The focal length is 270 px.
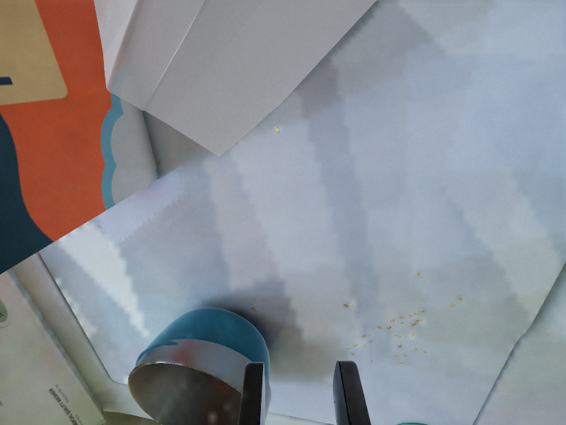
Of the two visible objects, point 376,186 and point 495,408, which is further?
point 495,408

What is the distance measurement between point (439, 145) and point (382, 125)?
3.5cm

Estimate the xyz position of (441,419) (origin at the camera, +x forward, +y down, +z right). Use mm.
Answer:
(273, 208, 160)

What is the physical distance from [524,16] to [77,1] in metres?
0.211

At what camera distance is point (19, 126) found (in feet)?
0.366

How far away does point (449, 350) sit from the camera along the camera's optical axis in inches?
8.95

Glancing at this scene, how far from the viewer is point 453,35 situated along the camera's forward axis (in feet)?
0.432

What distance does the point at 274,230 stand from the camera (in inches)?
8.02

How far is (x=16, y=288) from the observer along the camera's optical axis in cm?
28.2

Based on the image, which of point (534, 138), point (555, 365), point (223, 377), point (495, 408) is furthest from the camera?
point (495, 408)

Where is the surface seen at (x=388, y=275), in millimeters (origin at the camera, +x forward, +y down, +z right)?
(203, 47, 79)

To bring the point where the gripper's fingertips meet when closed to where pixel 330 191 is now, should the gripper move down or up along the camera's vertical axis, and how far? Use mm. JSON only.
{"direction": "up", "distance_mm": 78}

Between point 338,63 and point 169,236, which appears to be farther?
point 169,236

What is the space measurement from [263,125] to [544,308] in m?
0.251

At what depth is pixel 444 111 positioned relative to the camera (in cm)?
14.7

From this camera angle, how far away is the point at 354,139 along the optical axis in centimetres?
16.2

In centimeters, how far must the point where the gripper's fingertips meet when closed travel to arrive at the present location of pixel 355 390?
2.4

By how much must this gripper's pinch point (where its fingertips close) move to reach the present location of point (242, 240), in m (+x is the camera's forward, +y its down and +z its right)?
(0.108, -0.042, -0.039)

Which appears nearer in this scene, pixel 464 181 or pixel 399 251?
pixel 464 181

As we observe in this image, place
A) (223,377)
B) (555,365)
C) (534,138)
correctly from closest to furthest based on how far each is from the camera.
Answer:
(534,138)
(223,377)
(555,365)

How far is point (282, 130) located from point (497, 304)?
198 mm

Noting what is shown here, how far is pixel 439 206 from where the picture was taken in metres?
0.172

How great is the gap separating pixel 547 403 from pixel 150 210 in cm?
37.9

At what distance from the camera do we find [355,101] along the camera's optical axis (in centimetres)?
15.3

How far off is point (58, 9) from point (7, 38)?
0.104ft

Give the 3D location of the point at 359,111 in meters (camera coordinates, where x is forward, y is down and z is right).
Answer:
(0.155, -0.058, 0.043)

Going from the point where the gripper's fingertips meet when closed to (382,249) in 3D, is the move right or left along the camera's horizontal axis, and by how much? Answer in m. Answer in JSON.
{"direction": "right", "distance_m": 0.064}
